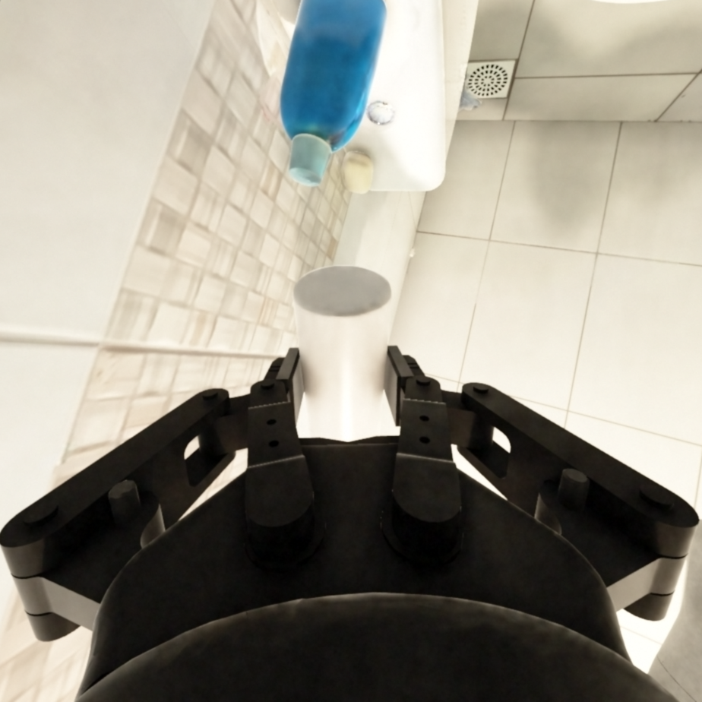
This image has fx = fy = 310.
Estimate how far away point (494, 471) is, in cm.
9.6
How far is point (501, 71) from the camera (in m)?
1.059
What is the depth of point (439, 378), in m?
1.167
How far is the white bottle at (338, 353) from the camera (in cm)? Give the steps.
Actual span ≈ 3.7 cm
Edges: (299, 353), (386, 353)
Span in pixels = 386 - 299 = 87 px
Depth = focal length * actual span / span in pixels = 310 * 3.7 / 87 = 13.2 cm
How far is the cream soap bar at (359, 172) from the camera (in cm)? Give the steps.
Actual span ≈ 4.6 cm
Edges: (342, 172), (372, 172)
Span in pixels = 372 - 342 = 30 px
Depth = focal length * actual span / span in pixels = 310 * 4.6 / 30 = 47.5 cm
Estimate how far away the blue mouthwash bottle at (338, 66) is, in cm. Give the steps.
Actual span ≈ 7.2 cm
Edges: (288, 54), (375, 75)
Span in pixels = sqrt((375 - 288)^2 + (75 - 54)^2) = 89 px
Depth = focal length * actual span / span in pixels = 310 * 7.2 / 89 = 25.1 cm
